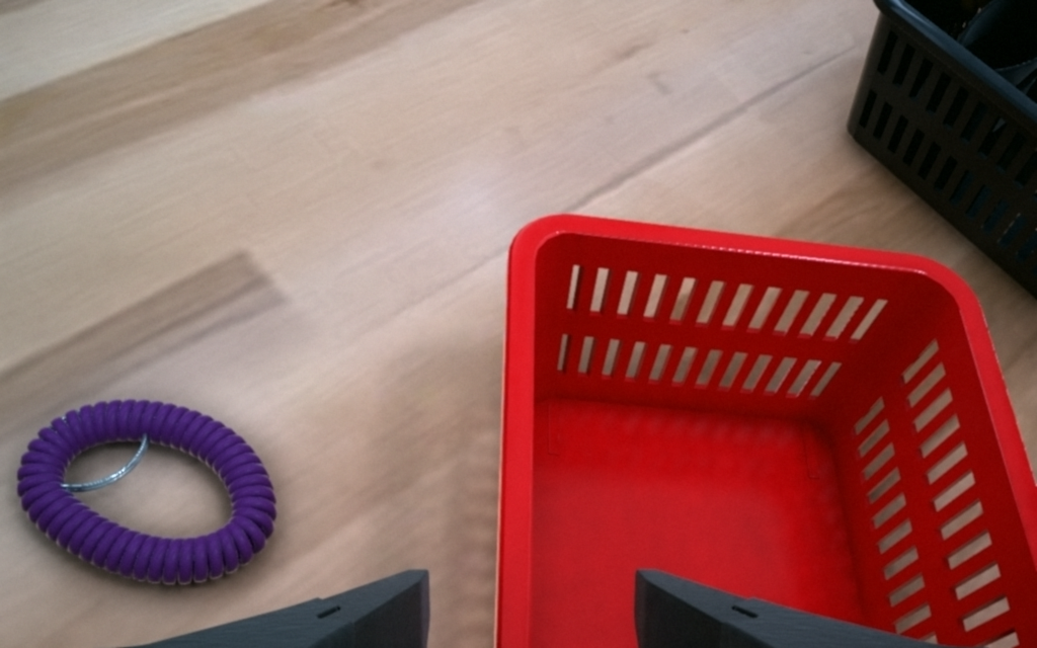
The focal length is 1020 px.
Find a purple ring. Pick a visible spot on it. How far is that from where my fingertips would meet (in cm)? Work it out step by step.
Where the fingertips would meet: pixel (532, 583), depth ≈ 17.9 cm
Purple ring: pixel (49, 461), depth ≈ 23.8 cm
Forward = object depth − fingertip depth = 23.8 − 17.9 = 5.9 cm
Right of the fingertips ≈ -11.2 cm
Down from the fingertips ≈ -1.4 cm
Straight-line distance = √(forward² + right² + down²) = √(5.9² + (-11.2)² + (-1.4)²) = 12.7 cm
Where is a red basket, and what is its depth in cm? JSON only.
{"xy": [762, 515], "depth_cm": 26.8}
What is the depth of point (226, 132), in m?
0.321
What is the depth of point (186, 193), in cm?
30.4
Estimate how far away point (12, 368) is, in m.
0.262
